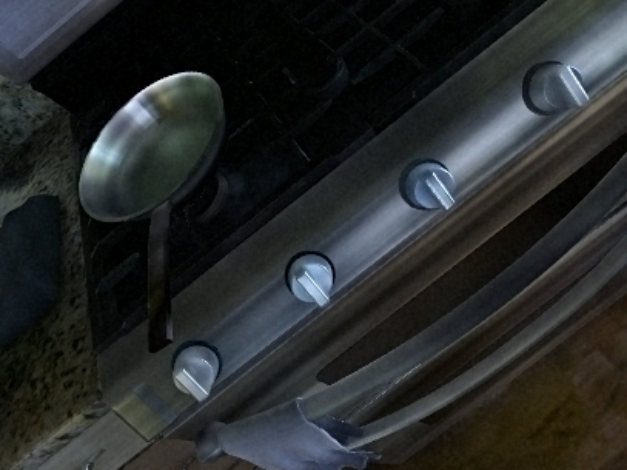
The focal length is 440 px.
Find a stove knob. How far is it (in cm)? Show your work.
Pixel: (430, 190)
Edges: (405, 187), (454, 187)
Size in the image = 454 − 405 = 49 px
True size ≈ 4.3 cm
Depth = focal length × true size ÷ size in the image = 440 × 4.3 ÷ 49 = 38.6 cm
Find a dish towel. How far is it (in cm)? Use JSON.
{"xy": [270, 435], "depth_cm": 44.3}
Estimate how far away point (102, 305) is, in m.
0.50
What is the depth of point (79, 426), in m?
0.47
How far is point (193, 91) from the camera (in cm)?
56.7
